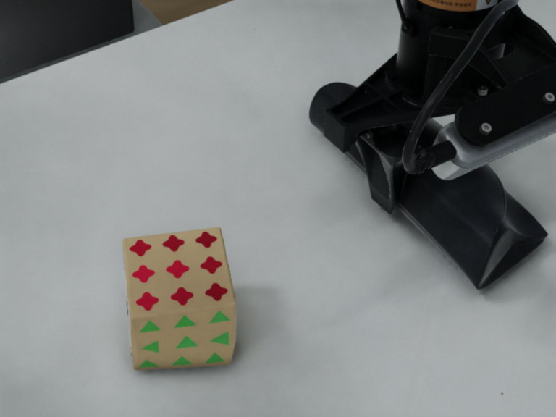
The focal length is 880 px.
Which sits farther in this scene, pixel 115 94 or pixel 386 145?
pixel 115 94

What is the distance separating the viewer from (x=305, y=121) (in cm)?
64.9

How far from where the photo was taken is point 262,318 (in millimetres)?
528

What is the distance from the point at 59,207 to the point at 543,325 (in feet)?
1.046

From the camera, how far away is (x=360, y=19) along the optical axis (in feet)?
2.422

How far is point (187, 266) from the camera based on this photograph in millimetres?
480

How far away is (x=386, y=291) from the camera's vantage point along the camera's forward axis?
54.6cm

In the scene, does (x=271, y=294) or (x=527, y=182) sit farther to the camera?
(x=527, y=182)

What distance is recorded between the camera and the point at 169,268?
0.479m

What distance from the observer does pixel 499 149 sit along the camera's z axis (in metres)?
0.444

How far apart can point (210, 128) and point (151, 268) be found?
7.32 inches

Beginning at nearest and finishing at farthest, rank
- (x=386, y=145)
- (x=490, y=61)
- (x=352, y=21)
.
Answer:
(x=490, y=61), (x=386, y=145), (x=352, y=21)

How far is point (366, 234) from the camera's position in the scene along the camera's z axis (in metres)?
0.577

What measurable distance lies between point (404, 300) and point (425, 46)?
15.6cm

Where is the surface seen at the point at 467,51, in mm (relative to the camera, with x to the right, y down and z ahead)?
(89, -73, 410)

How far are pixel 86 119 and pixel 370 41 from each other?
0.241 m

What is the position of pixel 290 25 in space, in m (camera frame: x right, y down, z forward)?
(0.011, -0.152, 0.728)

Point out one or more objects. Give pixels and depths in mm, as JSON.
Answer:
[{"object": "tan patterned cube", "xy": [173, 301], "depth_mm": 464}]
